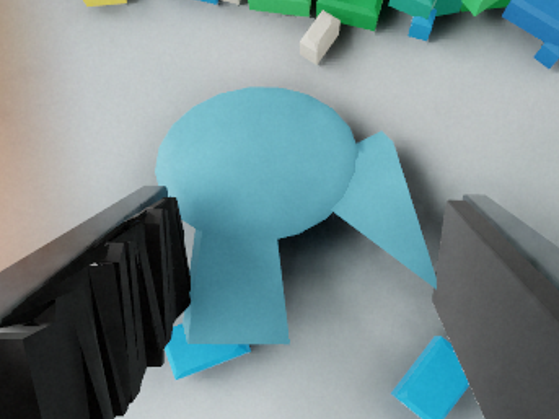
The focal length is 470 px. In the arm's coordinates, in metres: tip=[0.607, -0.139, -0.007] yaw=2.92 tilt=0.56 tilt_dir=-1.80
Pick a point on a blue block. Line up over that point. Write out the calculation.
Blue block: at (528, 8)
Where the gripper would land: (313, 258)
Error right in the image ≈ 0.040 m
Error up in the image ≈ 0.047 m
Image right, in the arm's axes = (cos(yaw), sin(yaw)) = (cos(2.92), sin(2.92)) = (-0.976, 0.220)
Image up, in the arm's axes = (-sin(yaw), cos(yaw)) = (-0.220, -0.976)
Move = error right × image right + error up × image up = 0.040 × (-0.976, 0.220) + 0.047 × (-0.220, -0.976) = (-0.049, -0.037) m
New position = tip + move = (0.607, -0.139) + (-0.049, -0.037) = (0.558, -0.176) m
Length of the move = √((-0.049)² + (-0.037)²) = 0.061 m
Lined up before the move (within 0.02 m)? 0.061 ≥ 0.02, so no
